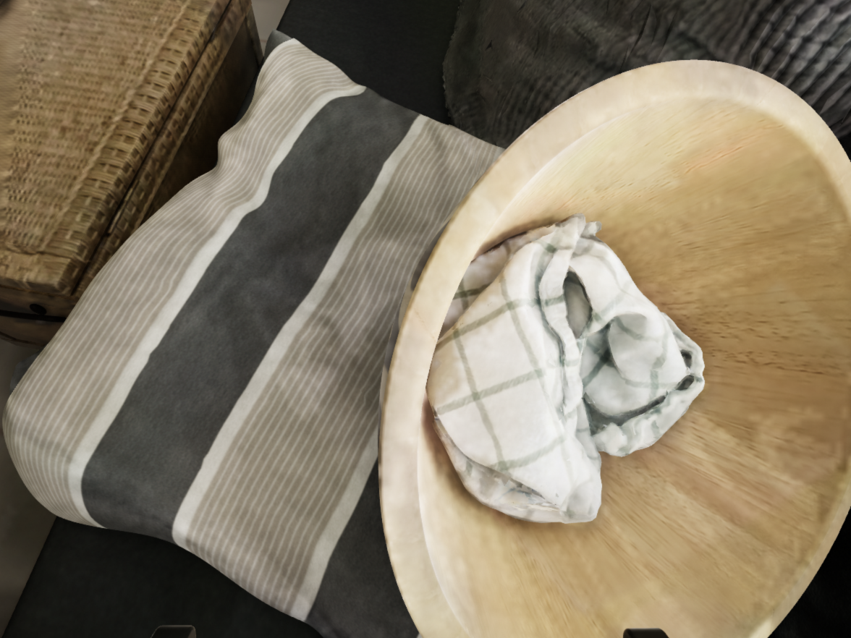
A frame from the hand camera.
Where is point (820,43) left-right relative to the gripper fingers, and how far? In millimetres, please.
302 to the right
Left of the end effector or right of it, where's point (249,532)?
left
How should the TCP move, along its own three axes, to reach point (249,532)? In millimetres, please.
91 to the left, 89 down, 153 forward
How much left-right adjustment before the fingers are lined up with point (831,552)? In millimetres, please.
312 to the right
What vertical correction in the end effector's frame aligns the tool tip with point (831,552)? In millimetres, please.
130 down
